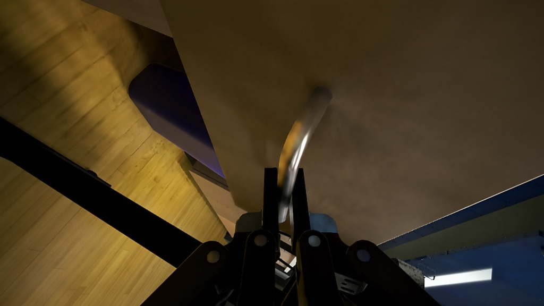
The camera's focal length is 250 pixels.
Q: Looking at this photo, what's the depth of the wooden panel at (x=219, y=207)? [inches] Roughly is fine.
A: 73
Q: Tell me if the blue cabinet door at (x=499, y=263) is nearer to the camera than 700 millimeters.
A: No.
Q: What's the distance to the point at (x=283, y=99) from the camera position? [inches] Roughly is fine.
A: 5
